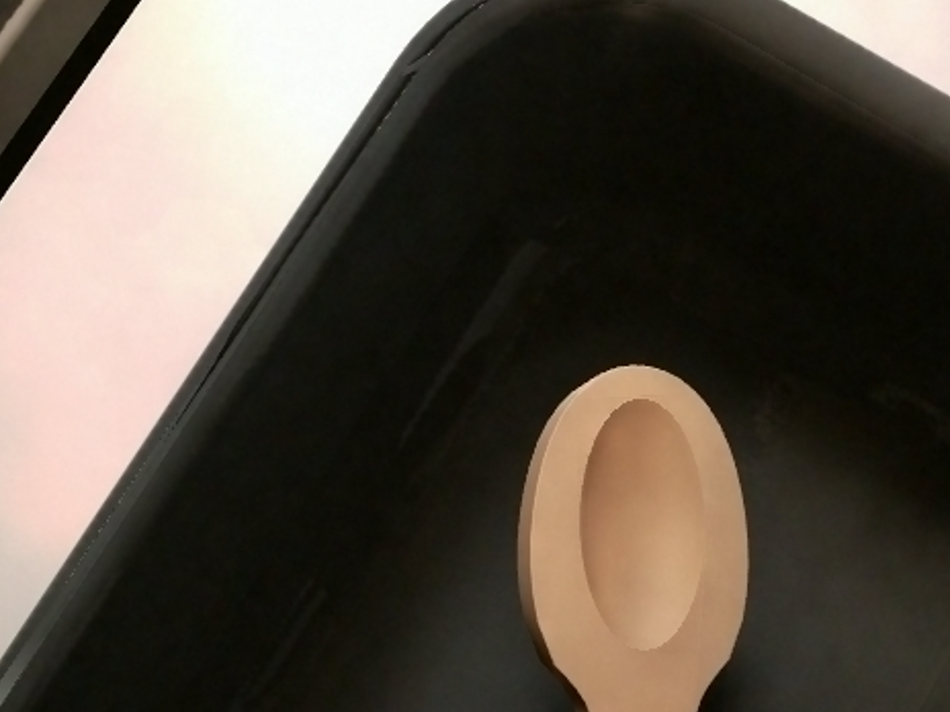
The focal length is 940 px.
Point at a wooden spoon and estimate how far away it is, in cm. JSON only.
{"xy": [607, 577], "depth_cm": 14.1}
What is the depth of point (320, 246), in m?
0.135
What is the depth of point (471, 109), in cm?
15.0
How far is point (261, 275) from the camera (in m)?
0.134
